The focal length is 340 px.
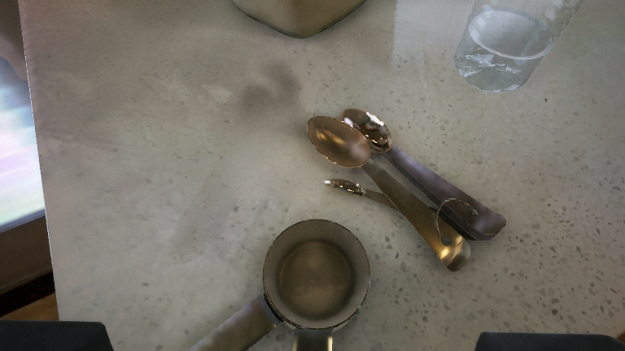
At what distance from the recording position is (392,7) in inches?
13.42

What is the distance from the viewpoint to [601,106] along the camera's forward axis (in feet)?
0.900

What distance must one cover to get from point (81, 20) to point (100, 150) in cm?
16.8

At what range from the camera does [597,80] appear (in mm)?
290

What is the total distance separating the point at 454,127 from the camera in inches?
10.35

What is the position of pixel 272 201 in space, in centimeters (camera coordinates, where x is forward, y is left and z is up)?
(22.9, 2.7, -1.8)

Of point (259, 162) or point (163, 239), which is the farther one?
point (259, 162)

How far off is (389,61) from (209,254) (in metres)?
0.221

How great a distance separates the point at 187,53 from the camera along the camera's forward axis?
0.305 metres

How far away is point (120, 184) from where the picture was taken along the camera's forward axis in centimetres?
23.5

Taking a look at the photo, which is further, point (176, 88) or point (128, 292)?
point (176, 88)

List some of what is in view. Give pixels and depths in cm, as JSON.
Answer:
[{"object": "measuring spoons", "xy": [354, 132], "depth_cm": 24.3}, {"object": "small metal measuring cup", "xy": [318, 264], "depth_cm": 20.0}]

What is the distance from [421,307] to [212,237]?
0.134m

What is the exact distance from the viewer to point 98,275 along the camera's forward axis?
0.203 meters

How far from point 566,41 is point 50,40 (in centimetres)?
48.2

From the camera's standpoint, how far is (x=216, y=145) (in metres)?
0.253

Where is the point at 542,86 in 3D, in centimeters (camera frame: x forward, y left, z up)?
(28.6, -19.5, 7.6)

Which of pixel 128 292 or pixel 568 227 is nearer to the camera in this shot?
pixel 128 292
